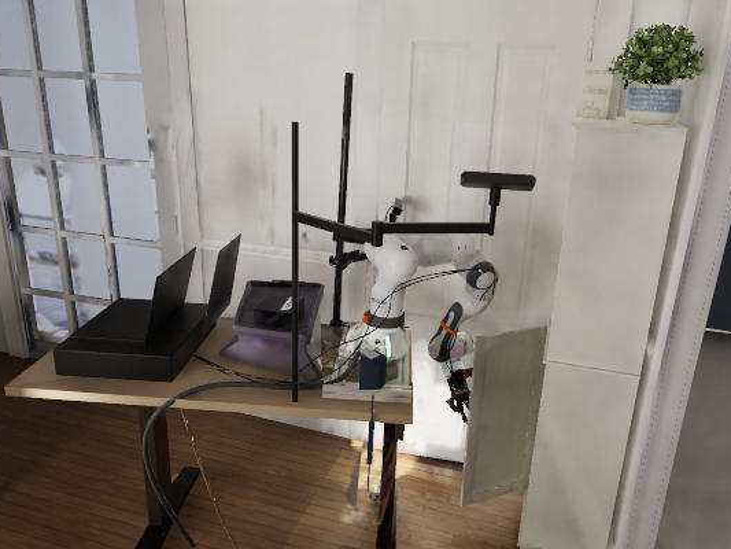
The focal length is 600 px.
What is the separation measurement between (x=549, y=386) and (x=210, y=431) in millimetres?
1702

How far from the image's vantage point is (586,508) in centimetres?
206.9

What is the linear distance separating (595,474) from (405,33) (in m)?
1.735

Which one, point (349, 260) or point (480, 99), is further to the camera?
point (480, 99)

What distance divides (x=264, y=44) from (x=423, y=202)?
0.947 metres

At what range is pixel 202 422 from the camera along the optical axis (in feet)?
9.837

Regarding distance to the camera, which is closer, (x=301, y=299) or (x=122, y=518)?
(x=301, y=299)

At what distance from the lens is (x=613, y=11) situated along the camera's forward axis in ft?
6.738

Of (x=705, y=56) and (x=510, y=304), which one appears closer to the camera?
(x=705, y=56)

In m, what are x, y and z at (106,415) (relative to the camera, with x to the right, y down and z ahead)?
(-1.288, 0.699, 3.023)

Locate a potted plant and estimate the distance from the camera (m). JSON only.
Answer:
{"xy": [661, 51], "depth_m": 1.618}

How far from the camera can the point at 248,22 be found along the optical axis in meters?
2.528

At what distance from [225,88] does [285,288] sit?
3.371 ft

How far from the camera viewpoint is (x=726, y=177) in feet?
4.905

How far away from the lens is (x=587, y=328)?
1881mm

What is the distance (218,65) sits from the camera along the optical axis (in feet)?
8.626

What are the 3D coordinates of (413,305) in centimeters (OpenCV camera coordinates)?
(20.9, 13.4, 259.2)

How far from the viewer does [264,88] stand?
2591 mm
